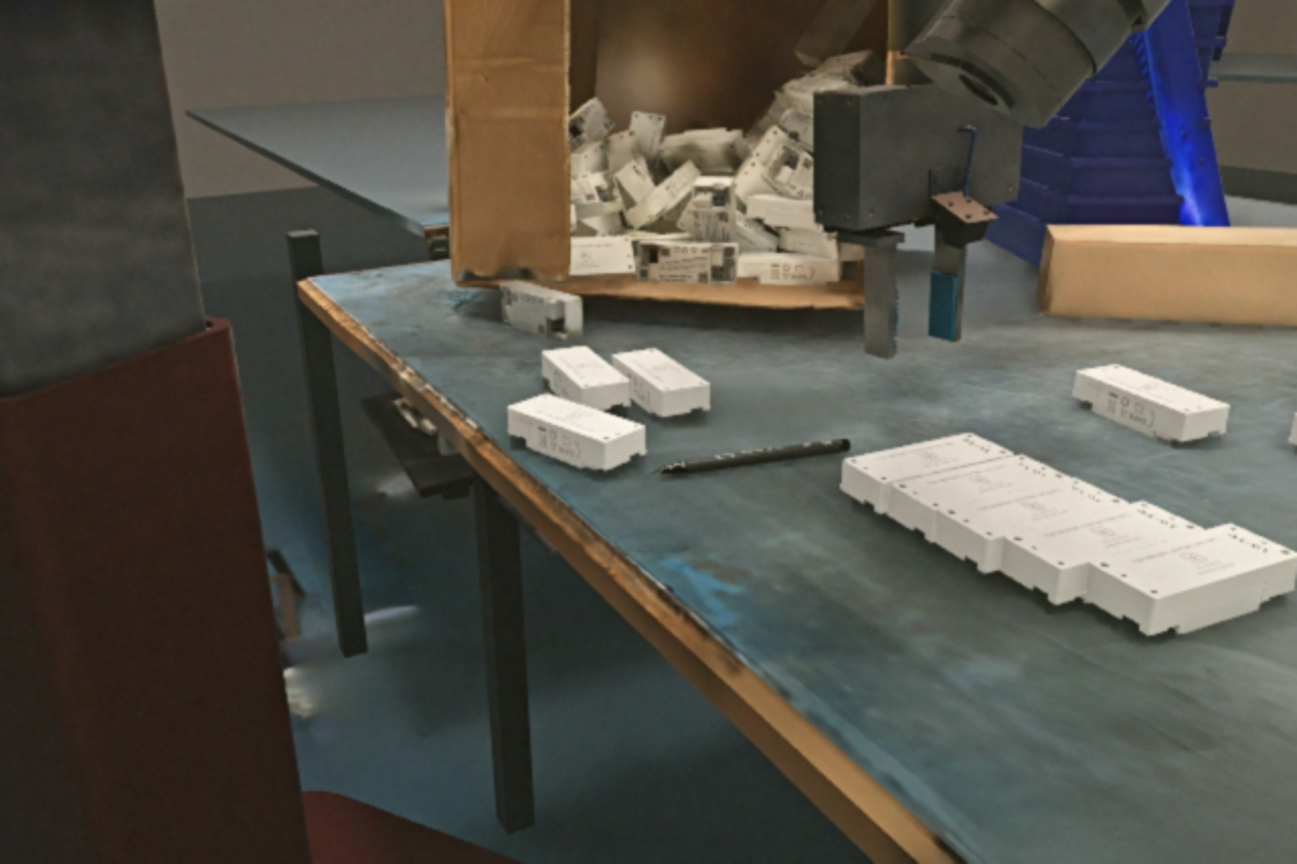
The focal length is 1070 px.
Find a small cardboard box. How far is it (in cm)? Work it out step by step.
Location: (1184, 255)
Edge pixels: (1182, 321), (1186, 226)
Size in pixels = √((1186 - 1182)² + (321 - 226)²) = 95 px
Actual size ≈ 9.0 cm
Depth = focal length × actual size / size in pixels = 1070 × 9.0 / 95 = 101.4 cm
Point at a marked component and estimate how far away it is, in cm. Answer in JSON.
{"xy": [1192, 573], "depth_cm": 49.6}
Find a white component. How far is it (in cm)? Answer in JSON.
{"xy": [595, 432], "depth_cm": 68.2}
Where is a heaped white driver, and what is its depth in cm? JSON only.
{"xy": [786, 164], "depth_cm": 103.5}
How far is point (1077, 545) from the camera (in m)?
0.524
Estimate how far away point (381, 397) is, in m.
1.863
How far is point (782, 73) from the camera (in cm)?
124.7
